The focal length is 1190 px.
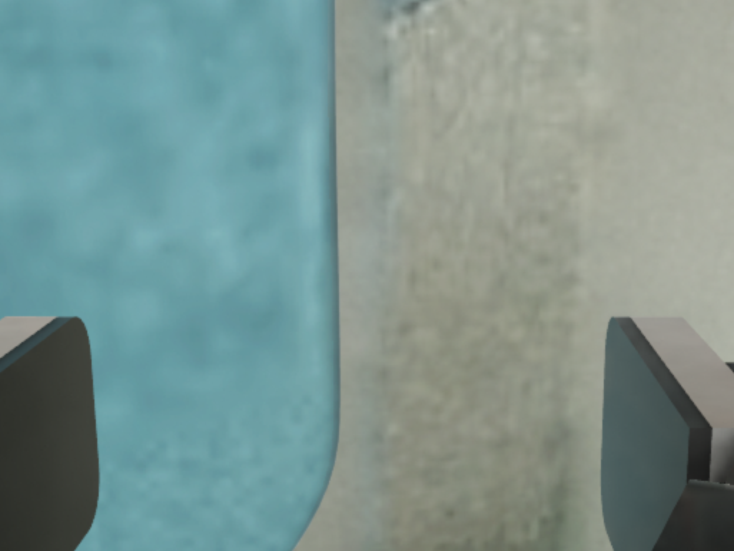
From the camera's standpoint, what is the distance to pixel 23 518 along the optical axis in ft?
0.336

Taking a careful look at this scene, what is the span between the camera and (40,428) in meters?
0.107

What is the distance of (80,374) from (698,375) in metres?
0.060

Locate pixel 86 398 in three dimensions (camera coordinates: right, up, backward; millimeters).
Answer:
(-28, -12, -120)

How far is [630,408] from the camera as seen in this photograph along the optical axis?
104mm

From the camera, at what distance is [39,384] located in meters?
0.107

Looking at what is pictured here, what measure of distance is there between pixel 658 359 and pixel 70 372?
5.5cm

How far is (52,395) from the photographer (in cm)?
11.0

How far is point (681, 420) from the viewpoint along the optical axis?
0.083 metres

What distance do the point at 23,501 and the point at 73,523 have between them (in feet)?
0.046

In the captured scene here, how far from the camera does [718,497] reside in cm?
5.3

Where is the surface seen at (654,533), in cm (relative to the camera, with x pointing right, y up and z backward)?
(2.3, -2.0, -9.3)

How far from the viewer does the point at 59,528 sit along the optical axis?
11.1 cm

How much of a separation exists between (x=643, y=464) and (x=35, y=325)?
0.057m

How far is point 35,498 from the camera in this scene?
0.105 metres

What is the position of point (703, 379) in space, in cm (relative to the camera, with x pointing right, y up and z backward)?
(2.6, -0.8, -9.2)
